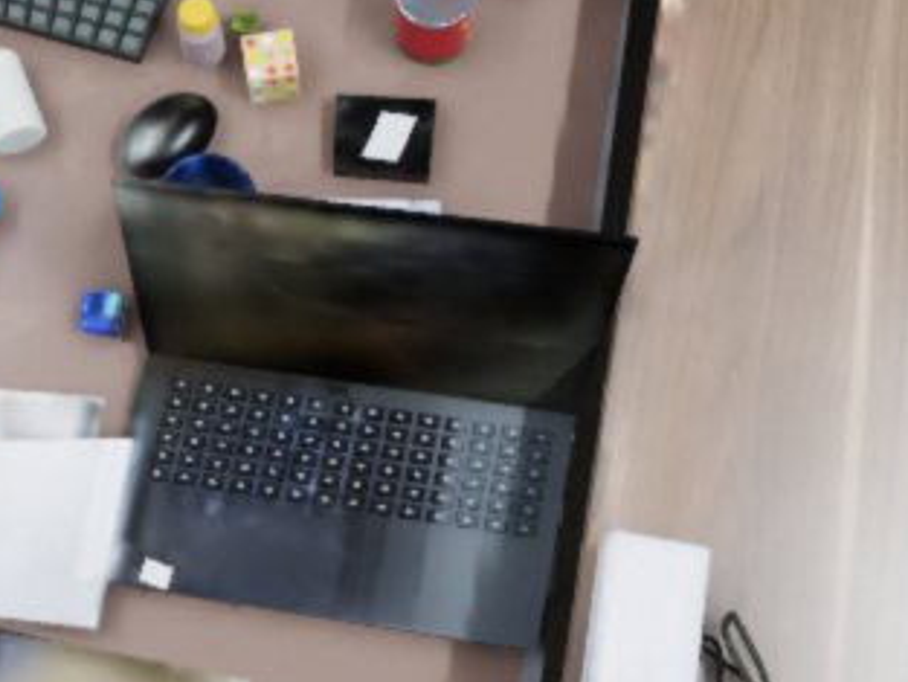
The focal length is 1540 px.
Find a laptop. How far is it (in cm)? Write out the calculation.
Location: (448, 349)
Opposite edges: (136, 392), (571, 442)
Apparent size = √((571 - 136)² + (442 - 392)²) = 438 px
Actual size ≈ 35.1 cm
Distance = focal length × actual size / apparent size = 1540 × 35.1 / 438 = 123.4 cm
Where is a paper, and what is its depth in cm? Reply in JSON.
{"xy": [65, 422], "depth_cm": 126.1}
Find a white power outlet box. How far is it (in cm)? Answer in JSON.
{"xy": [668, 610], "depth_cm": 102.7}
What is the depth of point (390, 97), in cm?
134.4
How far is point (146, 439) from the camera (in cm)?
124.0
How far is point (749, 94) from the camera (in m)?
1.227
